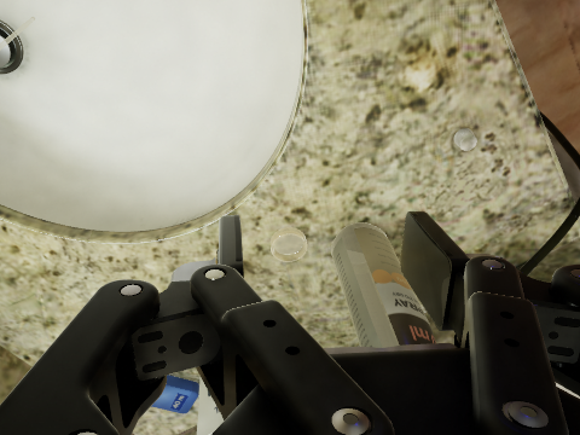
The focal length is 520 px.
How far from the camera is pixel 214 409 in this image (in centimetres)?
38.2

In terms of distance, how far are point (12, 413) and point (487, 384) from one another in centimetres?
7.4

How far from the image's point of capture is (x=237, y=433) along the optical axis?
0.266 feet

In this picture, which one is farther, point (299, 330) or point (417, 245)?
point (417, 245)

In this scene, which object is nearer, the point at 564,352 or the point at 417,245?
the point at 564,352

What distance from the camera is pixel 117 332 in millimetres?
102

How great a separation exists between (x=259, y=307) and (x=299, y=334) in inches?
0.45

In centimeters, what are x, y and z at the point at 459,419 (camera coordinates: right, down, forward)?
(2.7, 3.2, 8.5)

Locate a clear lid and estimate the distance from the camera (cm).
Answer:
(282, 247), 48.5 cm

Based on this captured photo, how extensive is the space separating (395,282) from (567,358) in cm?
28.4

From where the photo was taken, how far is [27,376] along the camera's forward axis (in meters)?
0.09

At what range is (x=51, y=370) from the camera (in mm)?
90

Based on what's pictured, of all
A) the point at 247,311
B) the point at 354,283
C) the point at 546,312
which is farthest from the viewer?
the point at 354,283

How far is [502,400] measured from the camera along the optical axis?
8.0 centimetres

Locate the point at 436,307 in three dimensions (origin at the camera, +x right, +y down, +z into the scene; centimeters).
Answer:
(4.0, 2.5, 14.7)

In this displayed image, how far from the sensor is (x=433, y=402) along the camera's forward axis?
0.09 metres

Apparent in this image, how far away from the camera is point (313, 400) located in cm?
7.8

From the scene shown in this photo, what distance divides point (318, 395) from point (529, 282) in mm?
79
